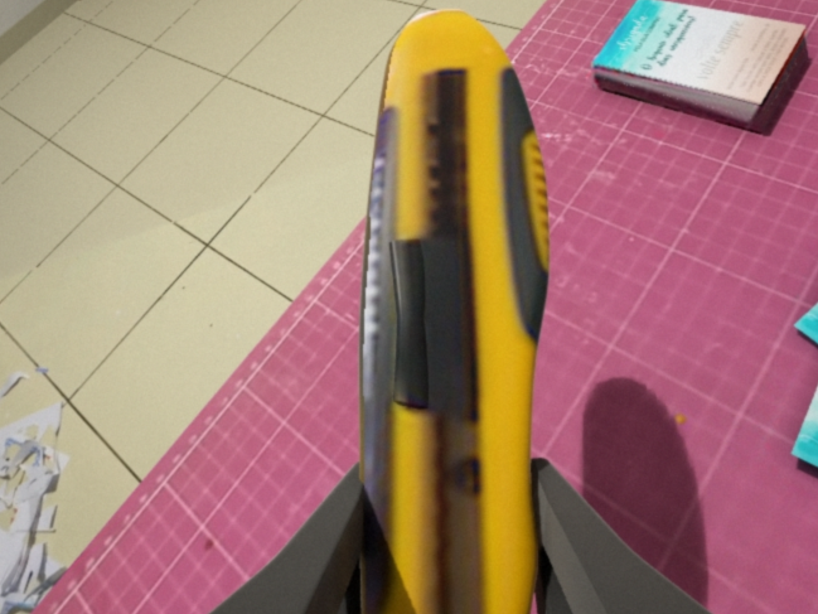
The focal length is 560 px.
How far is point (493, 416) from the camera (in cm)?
9.4
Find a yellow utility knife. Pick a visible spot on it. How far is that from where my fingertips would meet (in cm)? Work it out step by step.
Where the fingertips would meet: pixel (451, 485), depth ≈ 10.6 cm
Yellow utility knife: pixel (451, 243), depth ≈ 10.6 cm
Forward = object depth - fingertip depth = 10.6 - 10.6 = 0.0 cm
Right of the fingertips ≈ 0.0 cm
Down from the fingertips ≈ -4.6 cm
Distance = √(forward² + right² + down²) = √(0.0² + 0.0² + (-4.6)²) = 4.6 cm
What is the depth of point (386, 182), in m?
0.111
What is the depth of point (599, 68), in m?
0.278
